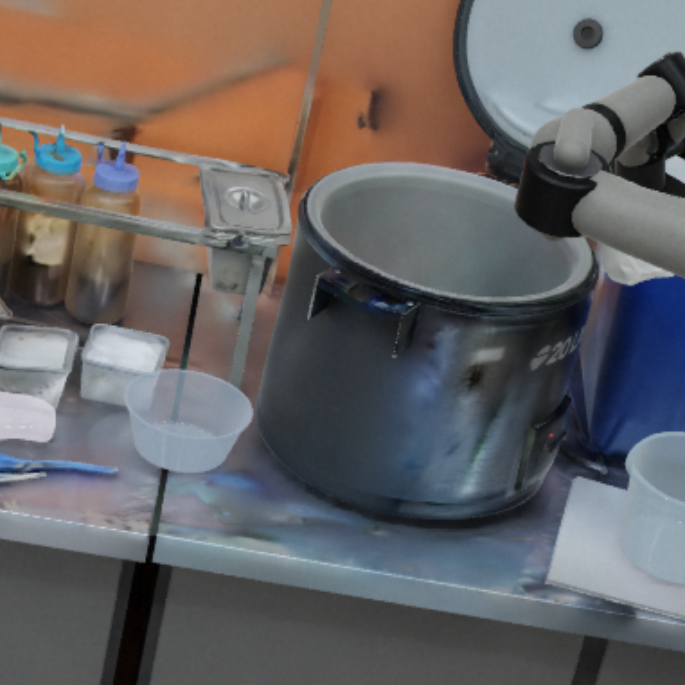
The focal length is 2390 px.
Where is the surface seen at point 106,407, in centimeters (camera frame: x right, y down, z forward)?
(-29.8, 8.2, 305.6)

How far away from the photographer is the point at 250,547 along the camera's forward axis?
9.320 feet

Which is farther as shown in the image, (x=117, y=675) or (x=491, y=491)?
(x=117, y=675)

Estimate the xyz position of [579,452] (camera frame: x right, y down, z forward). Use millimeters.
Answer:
(316, 146, 3179)

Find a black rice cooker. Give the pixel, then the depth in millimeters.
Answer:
(355, 401), 2873 millimeters

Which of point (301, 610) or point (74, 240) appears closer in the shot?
point (301, 610)

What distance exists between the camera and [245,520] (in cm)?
288.8

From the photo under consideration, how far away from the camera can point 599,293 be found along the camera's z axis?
323.2cm

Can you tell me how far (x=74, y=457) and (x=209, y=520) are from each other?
195mm

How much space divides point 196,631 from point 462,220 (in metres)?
0.630

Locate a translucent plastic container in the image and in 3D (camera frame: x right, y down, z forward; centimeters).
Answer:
[202,409], at (-17.7, 8.4, 304.3)

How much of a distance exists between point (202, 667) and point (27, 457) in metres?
0.346

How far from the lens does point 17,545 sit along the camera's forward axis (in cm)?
292.1

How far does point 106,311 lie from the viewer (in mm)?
3219

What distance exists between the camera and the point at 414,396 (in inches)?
112.00

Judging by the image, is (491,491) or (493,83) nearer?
(491,491)

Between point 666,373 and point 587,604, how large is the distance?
1.244ft

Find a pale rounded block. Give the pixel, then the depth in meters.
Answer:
(6, 409), 2.954 meters

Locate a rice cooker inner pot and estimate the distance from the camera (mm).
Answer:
(409,243), 3128 mm

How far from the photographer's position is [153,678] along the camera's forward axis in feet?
9.883

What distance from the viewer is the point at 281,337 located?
2966 millimetres
